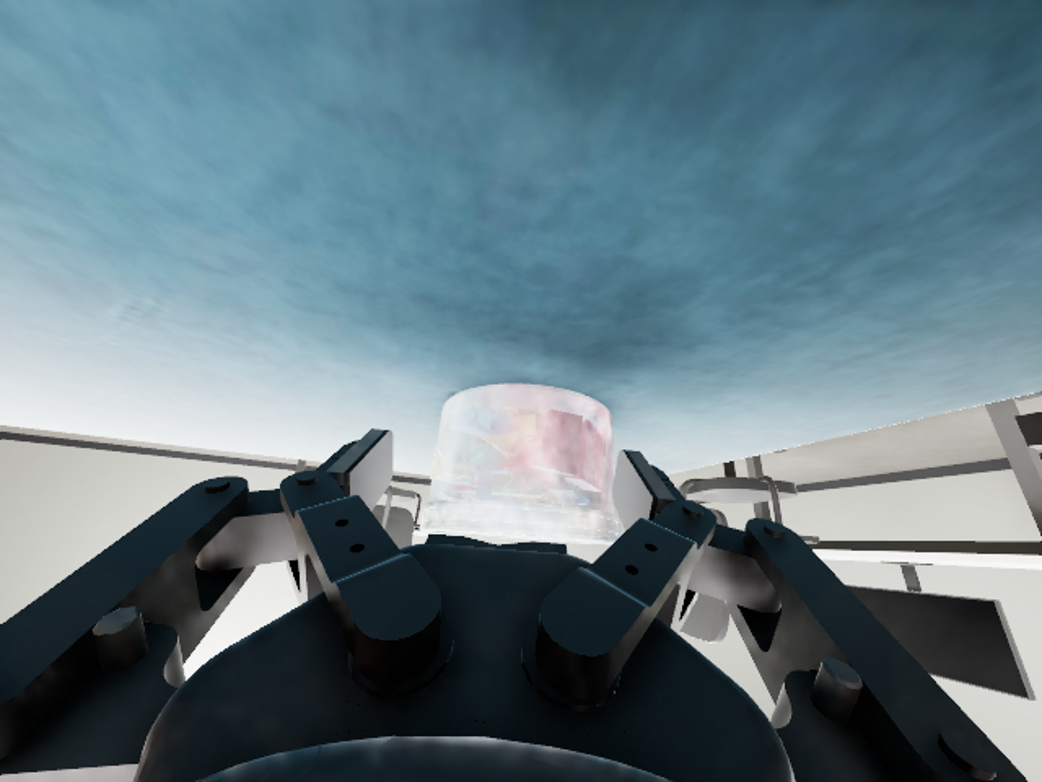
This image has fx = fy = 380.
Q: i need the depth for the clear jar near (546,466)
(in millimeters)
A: Roughly 162 mm from the viewpoint.
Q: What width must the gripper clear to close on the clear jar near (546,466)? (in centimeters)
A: Looks like 5 cm.
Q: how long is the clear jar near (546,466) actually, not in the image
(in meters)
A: 0.09 m end to end.
